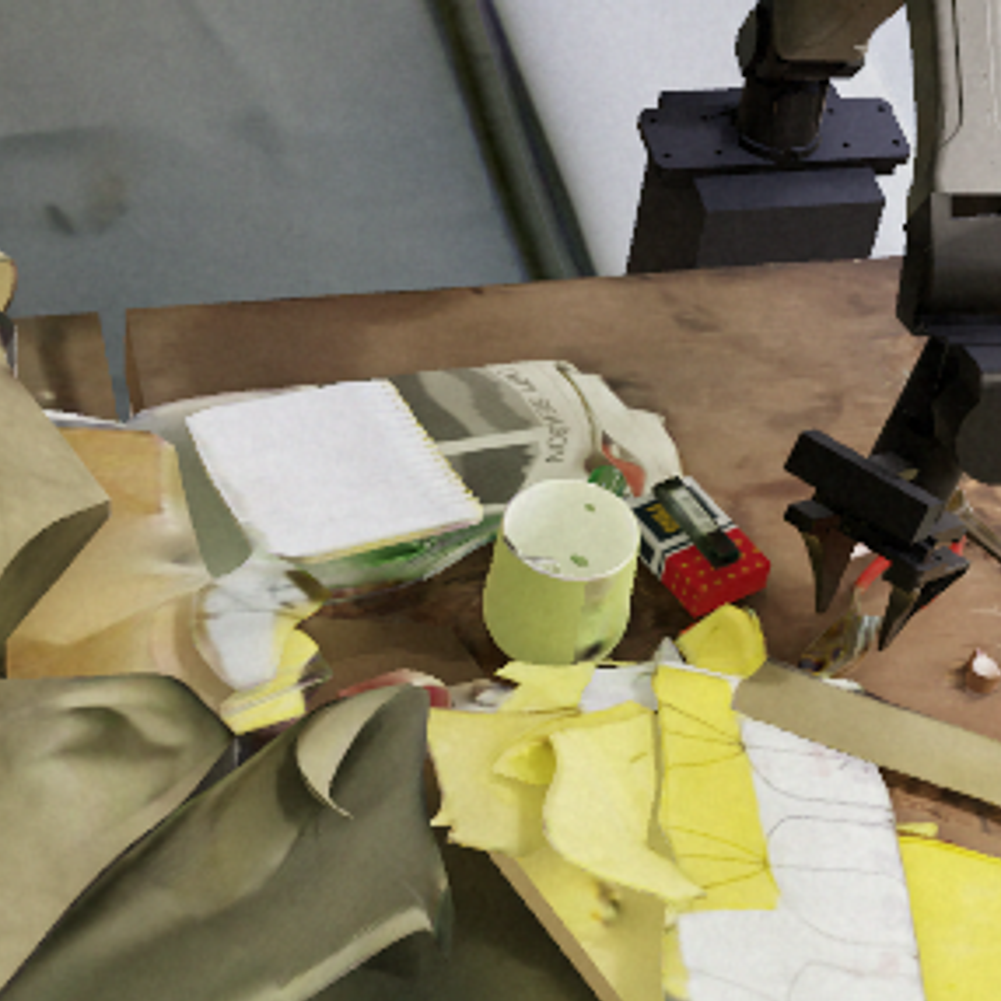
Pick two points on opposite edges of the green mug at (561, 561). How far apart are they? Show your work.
Actual size ≈ 11.8 cm
Edges: (547, 664), (574, 479)
Size in pixels = √((574 − 547)² + (664 − 479)²) = 187 px
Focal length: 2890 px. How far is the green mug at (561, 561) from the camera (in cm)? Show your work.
Depth = focal length × actual size ÷ size in pixels = 2890 × 11.8 ÷ 187 = 182.4 cm
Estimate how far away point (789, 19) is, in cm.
201.6
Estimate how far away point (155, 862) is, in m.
1.61
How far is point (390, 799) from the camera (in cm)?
166.8
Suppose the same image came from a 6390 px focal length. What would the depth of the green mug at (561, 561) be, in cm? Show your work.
Depth = focal length × actual size ÷ size in pixels = 6390 × 11.8 ÷ 187 = 403.2 cm
